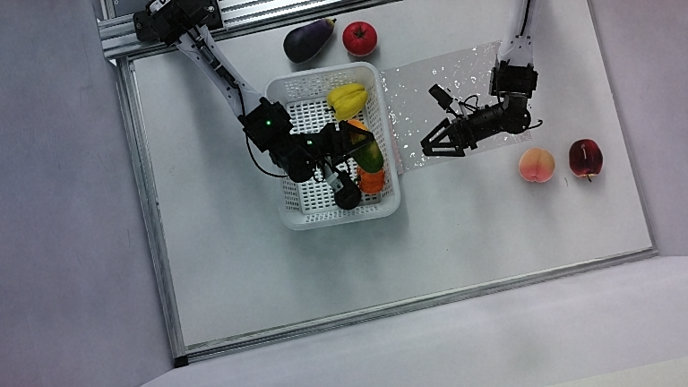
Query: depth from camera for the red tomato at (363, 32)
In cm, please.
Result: Approx. 149 centimeters.
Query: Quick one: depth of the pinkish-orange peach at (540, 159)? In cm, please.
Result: Approx. 143 centimeters.
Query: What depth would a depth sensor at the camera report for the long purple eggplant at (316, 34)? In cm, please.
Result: Approx. 150 centimeters.
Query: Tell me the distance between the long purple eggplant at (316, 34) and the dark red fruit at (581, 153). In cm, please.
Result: Approx. 66 centimeters.
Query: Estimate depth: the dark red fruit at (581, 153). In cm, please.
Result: Approx. 144 centimeters.
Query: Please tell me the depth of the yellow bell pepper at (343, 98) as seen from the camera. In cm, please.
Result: Approx. 146 centimeters.
